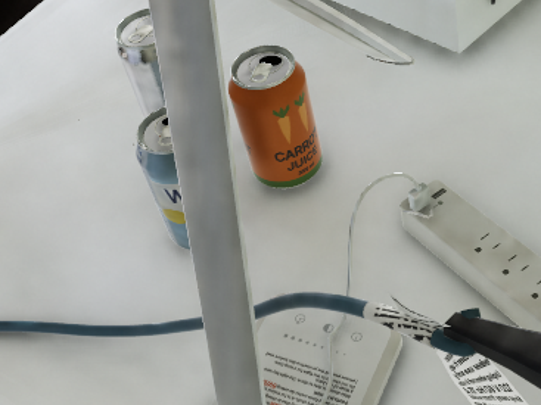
<question>Relative to the white power strip at (440,218), how far back does the surface at (53,24) sit (millimetres)? Leave out the unit.</question>
<answer>349</answer>
<question>camera-to-orange soda can at (285,106) minus camera-to-surface at (213,18) (millimetres)? Leave out the unit.</question>
<answer>327</answer>
<question>What's the camera depth reading for the surface at (108,206) (millimetres)? Leave out the unit.</question>
<answer>834</answer>
<question>Which one is closer to the lens, the surface at (165,380) or the surface at (198,6), in this image?</question>
<answer>surface at (198,6)</answer>
<question>what is distance of the surface at (56,270) to the camera
Measure in millimetres. Leave out the unit.</question>
<answer>793</answer>
